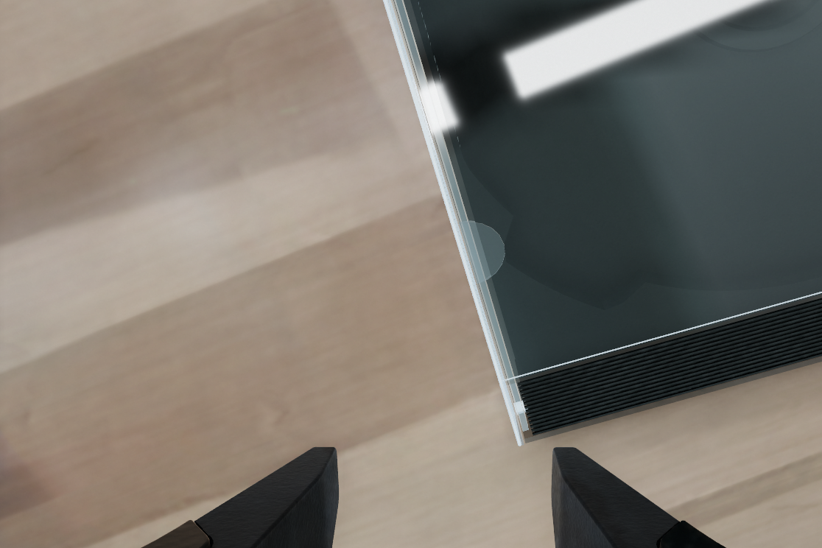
Of point (666, 386) and point (102, 465), which do my fingertips lie closer to? Reply in plain English.
Comparing distances from the fingertips to point (666, 386) and to point (102, 465), the shorter one belongs to point (666, 386).
From the fingertips, how far forward (along the gripper axis) is point (90, 515)? Reply in plain English.
Along where the gripper points, the separation between its tips and point (90, 515) is 0.034 meters.
Left or right: where is point (90, 515) relative to the jaws? Reply in plain English.
Horizontally, point (90, 515) is offset from the gripper to the left.
